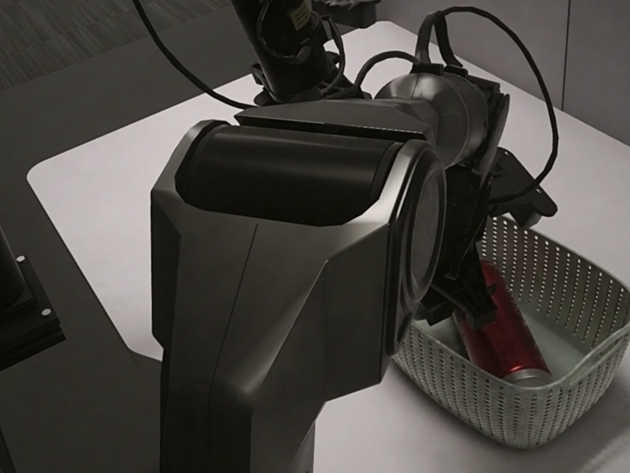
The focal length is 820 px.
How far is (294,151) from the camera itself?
0.292m

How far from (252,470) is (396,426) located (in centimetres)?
46.2

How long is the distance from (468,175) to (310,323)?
0.306m

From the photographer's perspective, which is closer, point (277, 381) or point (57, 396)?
point (277, 381)

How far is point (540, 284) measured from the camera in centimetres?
75.3

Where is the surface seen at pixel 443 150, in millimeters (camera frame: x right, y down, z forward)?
(69, -46, 440)

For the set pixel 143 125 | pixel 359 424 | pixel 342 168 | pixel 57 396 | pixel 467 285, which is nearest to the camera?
pixel 342 168

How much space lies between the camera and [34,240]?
224.8 centimetres

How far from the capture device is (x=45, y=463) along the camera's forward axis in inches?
65.39

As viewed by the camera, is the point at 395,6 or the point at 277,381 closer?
the point at 277,381

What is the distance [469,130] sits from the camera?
1.477ft

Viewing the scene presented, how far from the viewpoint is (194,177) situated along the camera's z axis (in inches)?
11.71

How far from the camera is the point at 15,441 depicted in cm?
171.7

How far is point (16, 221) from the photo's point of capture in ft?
7.638

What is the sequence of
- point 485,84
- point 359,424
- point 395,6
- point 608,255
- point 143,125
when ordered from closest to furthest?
point 485,84 < point 359,424 < point 608,255 < point 143,125 < point 395,6

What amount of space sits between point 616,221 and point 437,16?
1.485ft

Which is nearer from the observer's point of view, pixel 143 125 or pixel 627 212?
pixel 627 212

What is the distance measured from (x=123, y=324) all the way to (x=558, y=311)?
17.00 inches

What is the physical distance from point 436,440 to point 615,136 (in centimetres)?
47.7

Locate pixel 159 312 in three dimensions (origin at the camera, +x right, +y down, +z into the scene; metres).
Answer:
(-0.056, 0.028, 0.299)

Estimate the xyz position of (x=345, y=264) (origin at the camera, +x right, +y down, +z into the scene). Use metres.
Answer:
(0.010, 0.009, 0.264)

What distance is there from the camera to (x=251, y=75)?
1223mm

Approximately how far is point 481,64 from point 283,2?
54.5 cm
